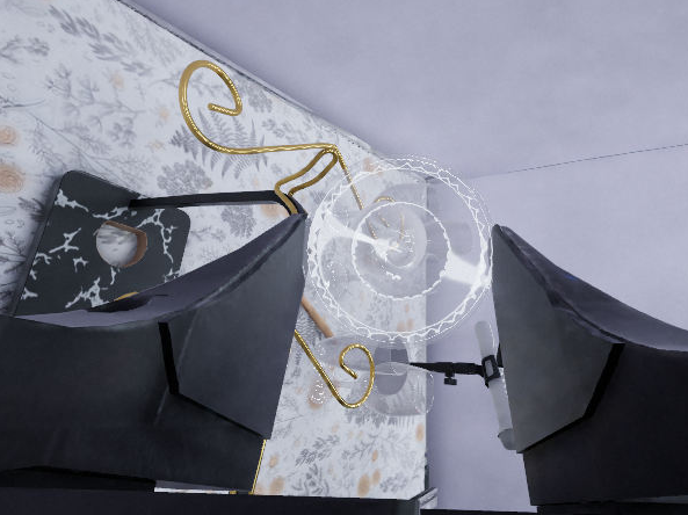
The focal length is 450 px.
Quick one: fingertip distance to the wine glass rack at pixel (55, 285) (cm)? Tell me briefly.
Something like 43.7 cm.
